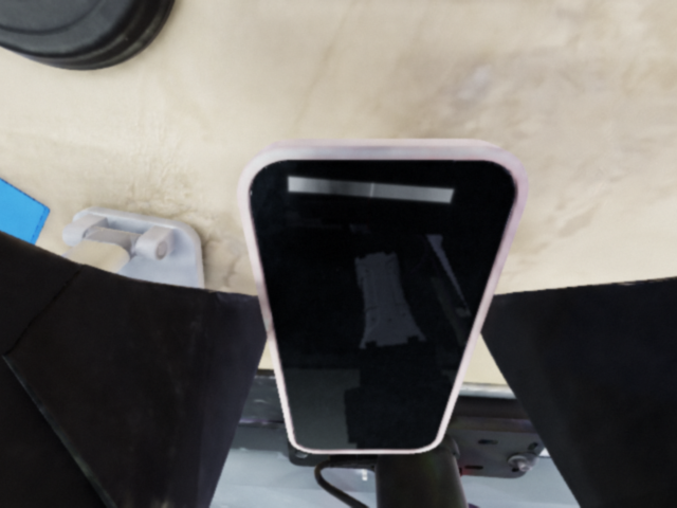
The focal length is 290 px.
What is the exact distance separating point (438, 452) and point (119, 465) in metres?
0.220

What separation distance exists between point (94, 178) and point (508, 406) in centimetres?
32.3

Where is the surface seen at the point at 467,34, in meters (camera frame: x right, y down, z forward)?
(0.053, -0.090, 0.116)

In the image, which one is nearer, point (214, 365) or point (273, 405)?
point (214, 365)

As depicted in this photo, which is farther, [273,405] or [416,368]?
[273,405]

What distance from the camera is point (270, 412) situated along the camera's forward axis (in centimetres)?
25.6

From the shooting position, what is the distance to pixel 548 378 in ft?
0.218

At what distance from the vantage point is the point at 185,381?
54 mm

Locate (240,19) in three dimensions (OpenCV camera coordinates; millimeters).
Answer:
(-40, -96, 118)

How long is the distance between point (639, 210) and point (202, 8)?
232 mm

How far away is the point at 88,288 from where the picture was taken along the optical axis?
3.5cm

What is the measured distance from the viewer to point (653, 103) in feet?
0.406

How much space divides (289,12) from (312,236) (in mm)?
100

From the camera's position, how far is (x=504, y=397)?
230 mm

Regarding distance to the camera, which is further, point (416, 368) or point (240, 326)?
point (416, 368)

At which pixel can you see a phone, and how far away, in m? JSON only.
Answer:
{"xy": [409, 271], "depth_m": 0.086}

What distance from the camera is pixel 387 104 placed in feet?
0.429

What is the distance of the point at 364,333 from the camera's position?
10.0cm
